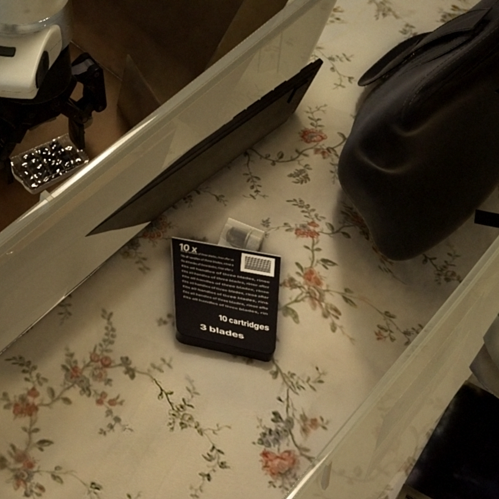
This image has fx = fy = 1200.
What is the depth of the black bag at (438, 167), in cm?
113.9
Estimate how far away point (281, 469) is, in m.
1.101
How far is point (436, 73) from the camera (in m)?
0.972
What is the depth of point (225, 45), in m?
1.122
